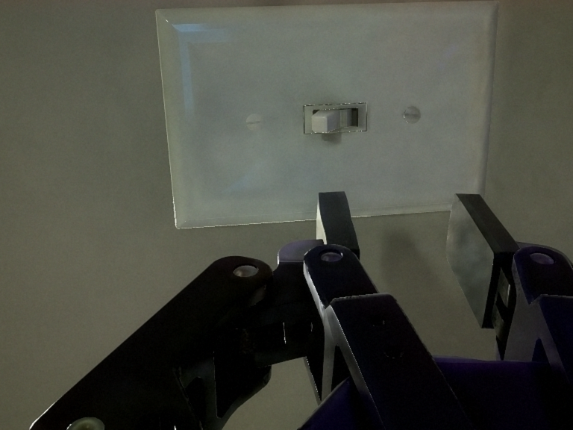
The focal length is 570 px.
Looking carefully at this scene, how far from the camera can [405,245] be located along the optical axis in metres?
0.243

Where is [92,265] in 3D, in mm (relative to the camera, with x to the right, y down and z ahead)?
(-77, 20, 228)

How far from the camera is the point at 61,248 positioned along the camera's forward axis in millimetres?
224

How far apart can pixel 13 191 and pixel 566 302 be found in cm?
19.1

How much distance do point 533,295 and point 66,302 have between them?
0.183 meters

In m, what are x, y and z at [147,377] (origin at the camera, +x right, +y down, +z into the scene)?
(-0.021, 0.025, 0.087)

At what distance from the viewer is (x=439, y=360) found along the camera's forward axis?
98mm

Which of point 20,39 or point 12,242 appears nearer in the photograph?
point 20,39

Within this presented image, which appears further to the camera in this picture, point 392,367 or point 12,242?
point 12,242

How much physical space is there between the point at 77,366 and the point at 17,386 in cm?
2.6

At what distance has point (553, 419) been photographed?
8.4 cm

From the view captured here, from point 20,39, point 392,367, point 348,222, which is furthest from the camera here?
point 20,39

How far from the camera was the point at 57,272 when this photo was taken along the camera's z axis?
227 mm

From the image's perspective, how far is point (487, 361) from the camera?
3.87 inches

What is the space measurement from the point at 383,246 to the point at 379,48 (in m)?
0.081

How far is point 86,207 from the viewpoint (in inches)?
8.67

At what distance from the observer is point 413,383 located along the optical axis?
0.081 meters
